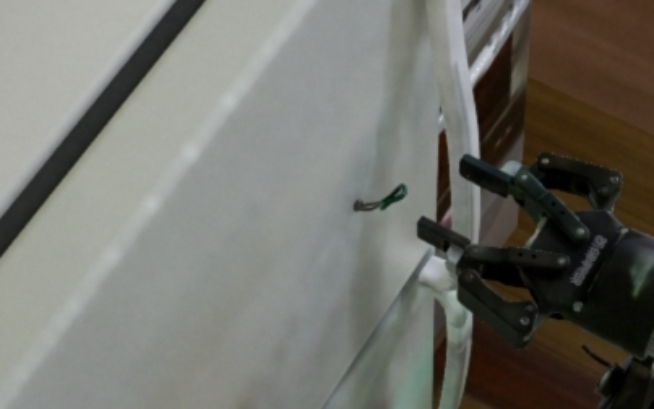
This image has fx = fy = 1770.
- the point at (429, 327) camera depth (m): 1.67
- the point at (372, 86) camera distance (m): 1.20
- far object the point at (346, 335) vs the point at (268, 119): point at (346, 335)
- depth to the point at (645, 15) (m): 3.11
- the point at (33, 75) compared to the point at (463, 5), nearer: point at (33, 75)
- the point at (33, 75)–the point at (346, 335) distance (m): 0.49
